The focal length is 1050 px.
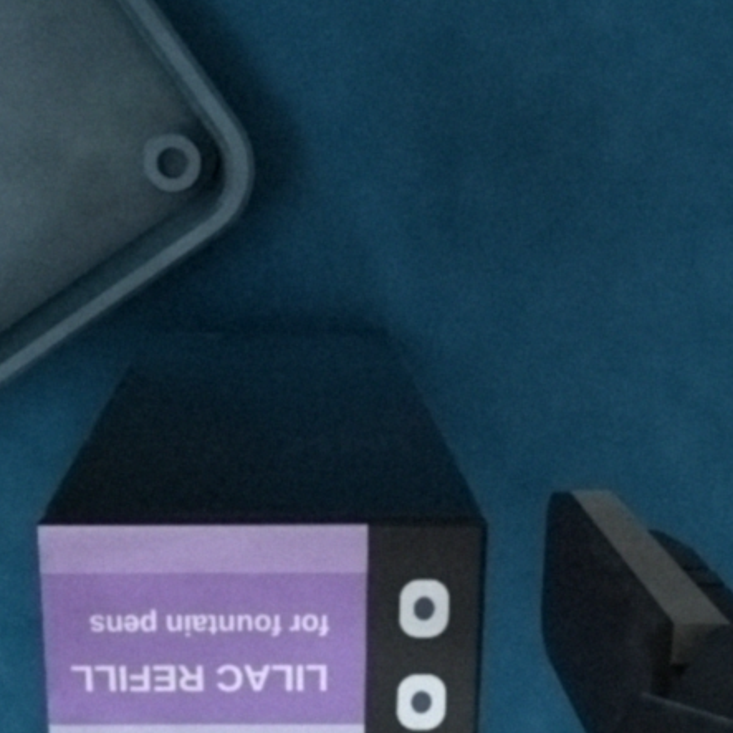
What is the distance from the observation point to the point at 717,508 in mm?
222

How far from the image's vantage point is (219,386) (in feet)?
0.526

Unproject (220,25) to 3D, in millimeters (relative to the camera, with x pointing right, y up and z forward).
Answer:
(-27, 63, 190)

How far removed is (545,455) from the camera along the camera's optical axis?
21.6 centimetres

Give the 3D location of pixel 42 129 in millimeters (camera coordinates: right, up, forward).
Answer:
(-60, 43, 188)

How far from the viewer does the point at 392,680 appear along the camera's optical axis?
0.115 metres

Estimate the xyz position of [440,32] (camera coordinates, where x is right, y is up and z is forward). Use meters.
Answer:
(0.013, 0.062, 0.194)

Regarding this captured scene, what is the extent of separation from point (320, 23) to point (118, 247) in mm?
55

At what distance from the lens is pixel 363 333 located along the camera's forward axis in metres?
0.200

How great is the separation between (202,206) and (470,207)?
0.175 feet

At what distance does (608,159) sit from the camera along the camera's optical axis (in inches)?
7.98

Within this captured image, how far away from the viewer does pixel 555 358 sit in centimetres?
21.1

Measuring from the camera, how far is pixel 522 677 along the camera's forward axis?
0.228 metres

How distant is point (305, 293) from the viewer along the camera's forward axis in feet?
0.669
